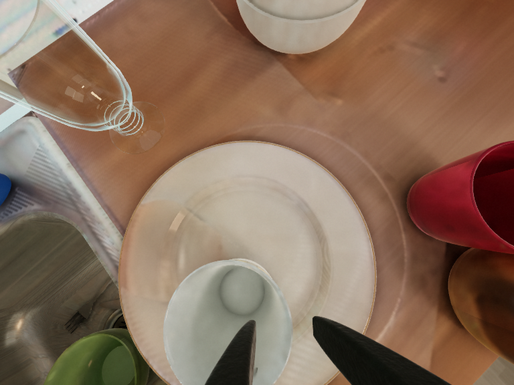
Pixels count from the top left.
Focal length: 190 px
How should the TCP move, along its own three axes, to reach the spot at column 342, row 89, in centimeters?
right: 10.0; up: 24.0; forward: 7.5
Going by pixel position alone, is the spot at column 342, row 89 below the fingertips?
no
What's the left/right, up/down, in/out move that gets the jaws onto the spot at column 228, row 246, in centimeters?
left: 4.2; up: 4.1; forward: 8.9
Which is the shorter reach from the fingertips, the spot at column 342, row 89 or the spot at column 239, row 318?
spot at column 239, row 318
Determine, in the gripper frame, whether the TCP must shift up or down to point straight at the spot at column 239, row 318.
down
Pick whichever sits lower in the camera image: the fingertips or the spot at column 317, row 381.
the spot at column 317, row 381
